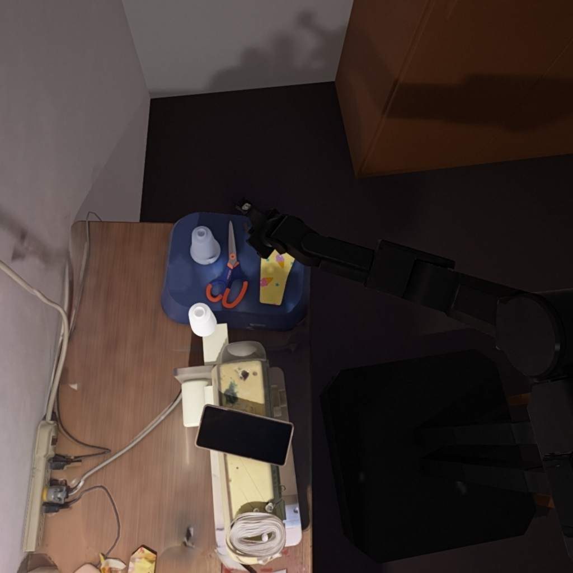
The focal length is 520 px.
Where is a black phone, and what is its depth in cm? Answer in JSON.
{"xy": [235, 432], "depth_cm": 95.1}
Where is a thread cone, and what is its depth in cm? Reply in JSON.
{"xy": [204, 247], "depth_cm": 119.4}
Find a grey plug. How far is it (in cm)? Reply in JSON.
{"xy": [56, 491], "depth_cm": 114.3}
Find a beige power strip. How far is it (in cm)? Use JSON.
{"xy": [37, 521], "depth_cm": 111.6}
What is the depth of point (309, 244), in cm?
107.6
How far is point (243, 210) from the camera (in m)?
1.137
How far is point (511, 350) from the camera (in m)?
0.778
